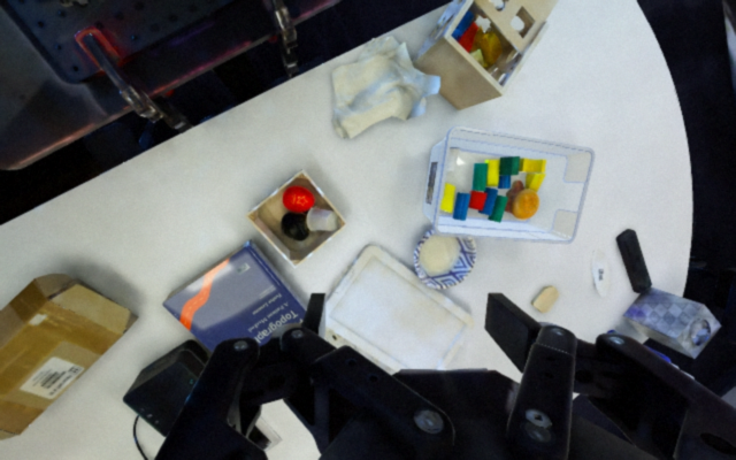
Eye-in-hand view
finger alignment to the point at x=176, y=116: left by 27 centimetres, up by 14 centimetres
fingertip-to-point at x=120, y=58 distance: 43 centimetres
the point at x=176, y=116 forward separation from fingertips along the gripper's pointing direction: 31 centimetres
